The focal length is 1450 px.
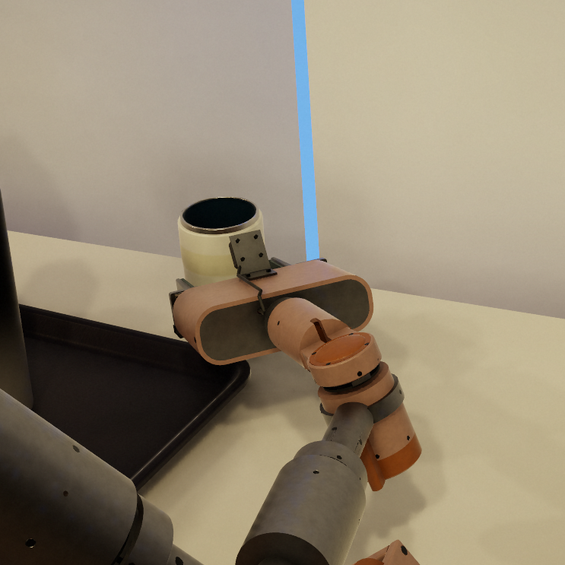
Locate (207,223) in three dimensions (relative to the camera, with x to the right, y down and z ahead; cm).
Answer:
(-6.8, -5.4, 131.9)

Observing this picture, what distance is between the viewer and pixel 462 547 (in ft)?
3.497

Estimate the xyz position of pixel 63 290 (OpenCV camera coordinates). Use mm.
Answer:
(-222, 8, 1473)

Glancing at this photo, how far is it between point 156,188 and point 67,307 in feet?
0.762

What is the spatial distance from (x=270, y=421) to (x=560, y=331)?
295mm

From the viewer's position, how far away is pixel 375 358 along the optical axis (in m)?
1.005

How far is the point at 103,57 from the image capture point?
156.8 centimetres

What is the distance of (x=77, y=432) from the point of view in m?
1.232

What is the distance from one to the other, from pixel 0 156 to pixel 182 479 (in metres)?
0.648

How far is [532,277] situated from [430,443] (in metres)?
0.339

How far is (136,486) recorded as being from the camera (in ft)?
3.697

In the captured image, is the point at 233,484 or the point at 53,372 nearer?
the point at 233,484

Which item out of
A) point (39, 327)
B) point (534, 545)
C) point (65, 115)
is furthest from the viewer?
point (65, 115)

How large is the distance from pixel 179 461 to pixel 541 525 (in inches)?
11.74

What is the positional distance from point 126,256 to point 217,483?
0.434 m

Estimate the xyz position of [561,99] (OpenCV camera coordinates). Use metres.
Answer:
(0.263, -0.173, 1.368)

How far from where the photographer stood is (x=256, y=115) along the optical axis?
1.527 meters

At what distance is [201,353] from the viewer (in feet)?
3.698

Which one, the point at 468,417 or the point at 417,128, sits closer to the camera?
the point at 468,417

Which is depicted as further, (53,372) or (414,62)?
(414,62)

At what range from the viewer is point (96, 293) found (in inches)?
57.51

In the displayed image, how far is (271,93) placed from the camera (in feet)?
4.947

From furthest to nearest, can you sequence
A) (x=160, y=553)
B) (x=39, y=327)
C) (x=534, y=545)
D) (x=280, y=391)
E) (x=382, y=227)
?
(x=382, y=227)
(x=39, y=327)
(x=280, y=391)
(x=534, y=545)
(x=160, y=553)
